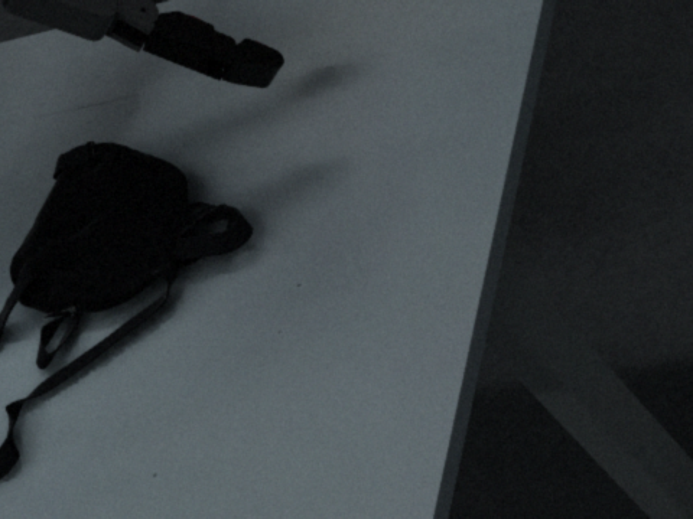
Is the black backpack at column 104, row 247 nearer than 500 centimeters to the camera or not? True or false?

True

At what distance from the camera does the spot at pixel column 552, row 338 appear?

Around 322 centimeters

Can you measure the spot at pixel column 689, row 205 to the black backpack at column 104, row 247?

Around 101 centimeters

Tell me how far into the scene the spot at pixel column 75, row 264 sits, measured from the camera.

Around 324 centimeters

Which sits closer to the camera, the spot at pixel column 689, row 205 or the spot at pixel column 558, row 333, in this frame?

The spot at pixel column 558, row 333

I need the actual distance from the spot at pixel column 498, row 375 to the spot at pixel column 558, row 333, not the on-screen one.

Around 71 centimeters

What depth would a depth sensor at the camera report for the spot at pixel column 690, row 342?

Around 379 centimeters

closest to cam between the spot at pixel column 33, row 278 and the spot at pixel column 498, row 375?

The spot at pixel column 33, row 278

